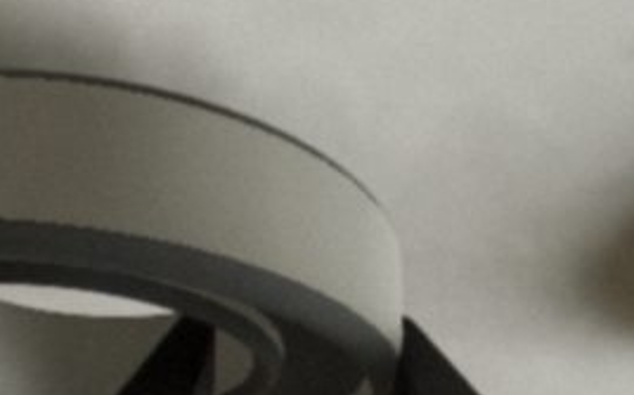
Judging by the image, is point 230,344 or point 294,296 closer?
point 294,296

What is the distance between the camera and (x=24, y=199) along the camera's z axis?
8.0 centimetres

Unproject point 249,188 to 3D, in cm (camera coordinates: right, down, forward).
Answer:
(-0.6, -0.1, 8.8)

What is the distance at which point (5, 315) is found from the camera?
132mm

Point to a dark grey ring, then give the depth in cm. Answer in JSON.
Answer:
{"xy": [162, 183], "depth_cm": 8.4}

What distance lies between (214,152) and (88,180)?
0.011 metres

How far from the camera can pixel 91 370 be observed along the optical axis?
133mm

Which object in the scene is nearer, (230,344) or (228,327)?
(228,327)

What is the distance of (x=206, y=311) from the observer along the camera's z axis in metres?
0.098

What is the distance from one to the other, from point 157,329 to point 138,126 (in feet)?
0.180

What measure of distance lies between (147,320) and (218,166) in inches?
2.12

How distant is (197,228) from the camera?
8.3cm

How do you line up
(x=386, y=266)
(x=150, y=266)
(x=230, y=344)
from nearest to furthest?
(x=150, y=266) < (x=386, y=266) < (x=230, y=344)

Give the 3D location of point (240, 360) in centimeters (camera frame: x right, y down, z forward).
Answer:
(-0.9, 1.9, 12.2)

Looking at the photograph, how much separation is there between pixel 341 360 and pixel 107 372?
1.33 inches

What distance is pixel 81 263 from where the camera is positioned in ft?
0.263

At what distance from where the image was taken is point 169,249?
8.2cm

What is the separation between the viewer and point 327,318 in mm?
91
